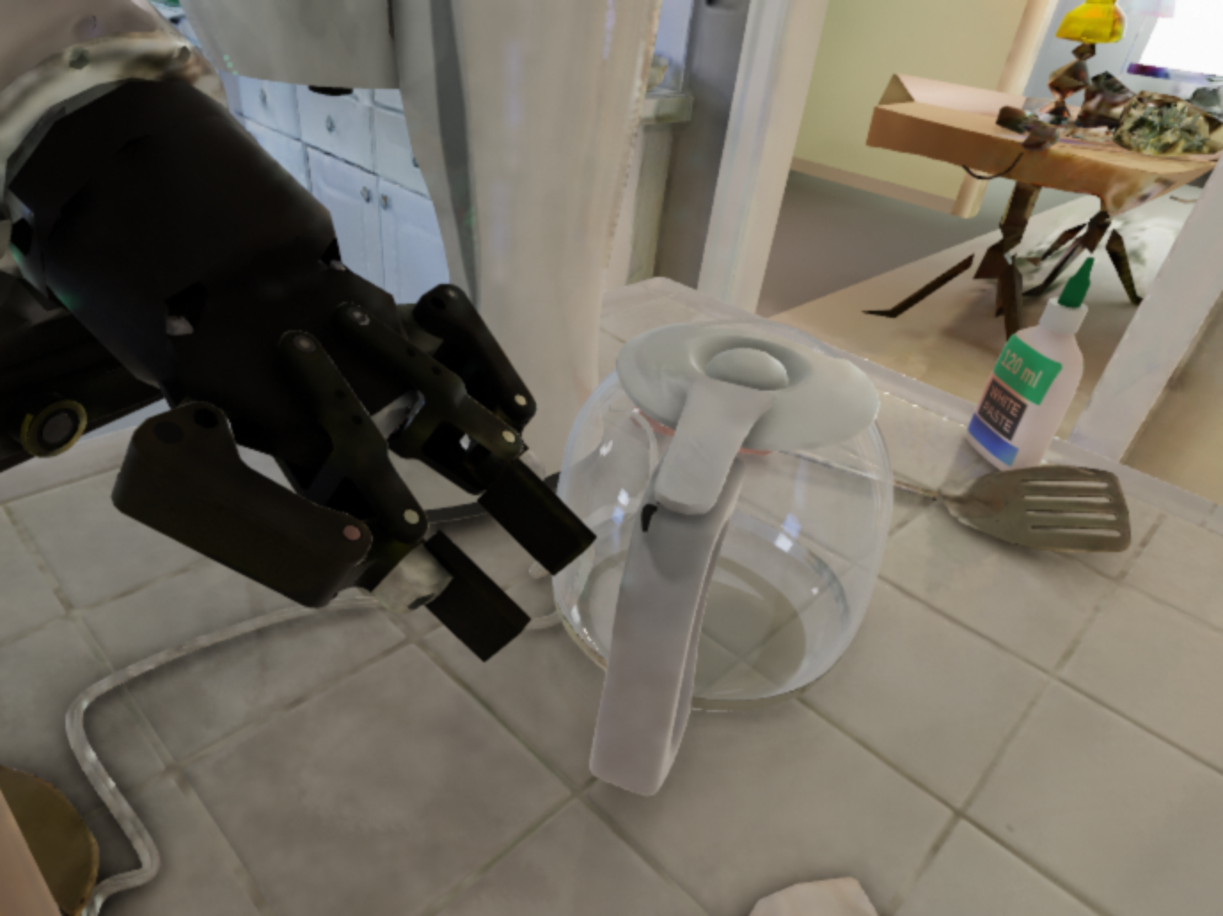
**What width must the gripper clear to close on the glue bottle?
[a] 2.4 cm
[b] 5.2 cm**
[b] 5.2 cm

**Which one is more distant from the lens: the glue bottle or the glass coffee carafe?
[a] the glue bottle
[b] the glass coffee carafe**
[a] the glue bottle

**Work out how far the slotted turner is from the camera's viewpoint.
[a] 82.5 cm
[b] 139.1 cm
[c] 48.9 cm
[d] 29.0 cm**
[c] 48.9 cm

